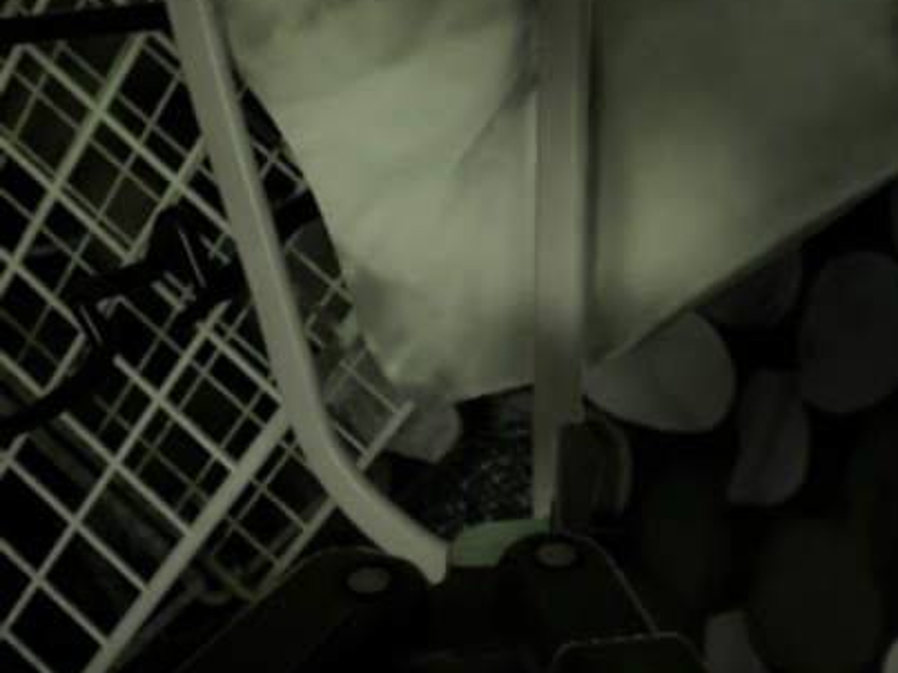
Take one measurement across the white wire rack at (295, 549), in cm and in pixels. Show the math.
True span: about 3.4 cm
Edge pixels: (238, 512), (296, 556)
Span in pixels = sqrt((296 - 238)^2 + (556 - 512)^2) = 73 px
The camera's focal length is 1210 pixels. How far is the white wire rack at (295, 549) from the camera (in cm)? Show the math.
Distance from the camera = focal length * true span / span in pixels = 1210 * 3.4 / 73 = 56.4 cm
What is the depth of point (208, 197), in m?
0.687
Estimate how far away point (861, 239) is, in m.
0.582
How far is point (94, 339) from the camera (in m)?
0.318
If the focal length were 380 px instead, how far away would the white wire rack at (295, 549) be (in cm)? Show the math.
Distance from the camera = focal length * true span / span in pixels = 380 * 3.4 / 73 = 17.7 cm
